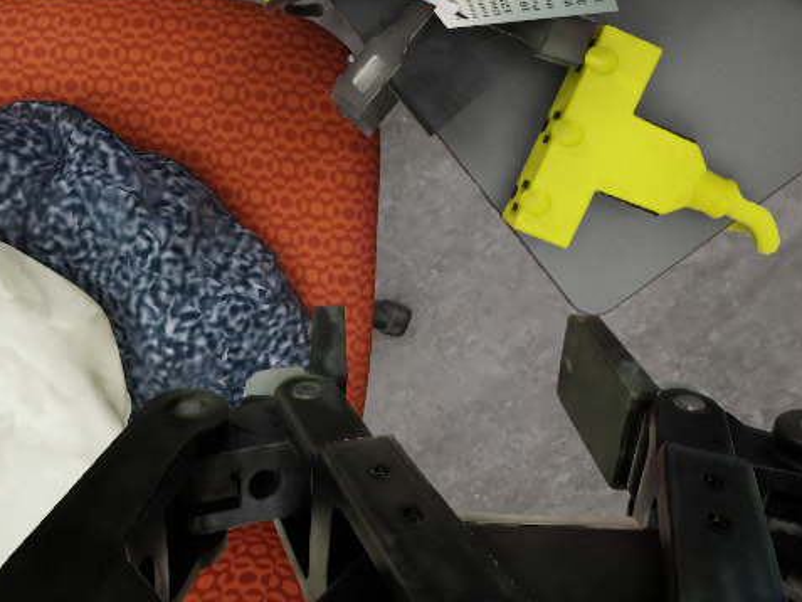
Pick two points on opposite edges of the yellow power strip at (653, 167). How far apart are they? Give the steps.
Real size ~ 10.7 cm
Opposite edges: (545, 119), (733, 204)
Size in the image = sqrt((733 - 545)**2 + (204 - 119)**2) = 206 px
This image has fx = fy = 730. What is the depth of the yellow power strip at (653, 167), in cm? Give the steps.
Distance = focal length * real size / size in the image = 730 * 10.7 / 206 = 37.9 cm
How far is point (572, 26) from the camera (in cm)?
35.5
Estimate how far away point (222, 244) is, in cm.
62.7
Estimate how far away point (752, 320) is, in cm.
114.2
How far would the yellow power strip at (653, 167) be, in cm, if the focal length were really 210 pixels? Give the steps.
Distance = focal length * real size / size in the image = 210 * 10.7 / 206 = 10.9 cm
